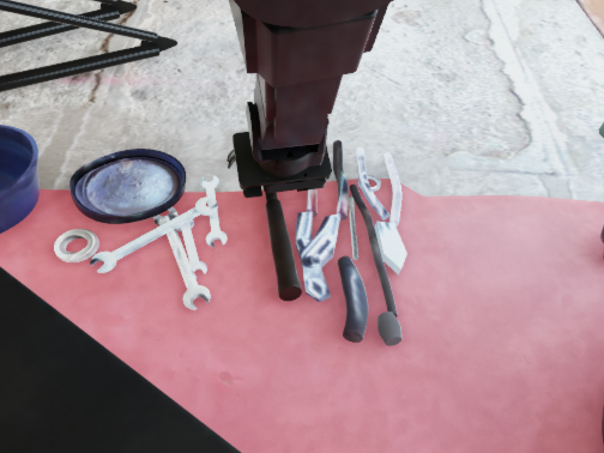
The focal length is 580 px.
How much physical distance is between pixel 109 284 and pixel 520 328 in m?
0.450

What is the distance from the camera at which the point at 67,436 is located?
12.01 inches

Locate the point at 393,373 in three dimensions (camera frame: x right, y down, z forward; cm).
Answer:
(9.7, 14.8, 59.9)

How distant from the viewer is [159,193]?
742 millimetres

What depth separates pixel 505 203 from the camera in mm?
754

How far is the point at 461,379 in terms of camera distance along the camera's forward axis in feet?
1.949

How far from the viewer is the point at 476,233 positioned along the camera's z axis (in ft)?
2.361

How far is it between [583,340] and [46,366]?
53.5 centimetres

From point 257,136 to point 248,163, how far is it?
87 mm

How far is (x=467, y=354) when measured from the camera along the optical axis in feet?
2.008

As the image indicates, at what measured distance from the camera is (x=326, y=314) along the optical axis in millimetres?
643

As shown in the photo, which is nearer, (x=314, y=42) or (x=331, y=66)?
(x=314, y=42)

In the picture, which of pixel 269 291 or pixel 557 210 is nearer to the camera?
pixel 269 291

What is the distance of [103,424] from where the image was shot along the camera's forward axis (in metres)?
0.308

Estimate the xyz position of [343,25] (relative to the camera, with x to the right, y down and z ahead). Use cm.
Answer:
(2.4, -11.3, 31.8)

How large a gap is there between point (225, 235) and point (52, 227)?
0.637 ft

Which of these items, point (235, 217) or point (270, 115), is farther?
point (235, 217)

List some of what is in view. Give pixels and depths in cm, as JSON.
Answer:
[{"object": "silver pliers", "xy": [385, 235], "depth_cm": 69.6}]
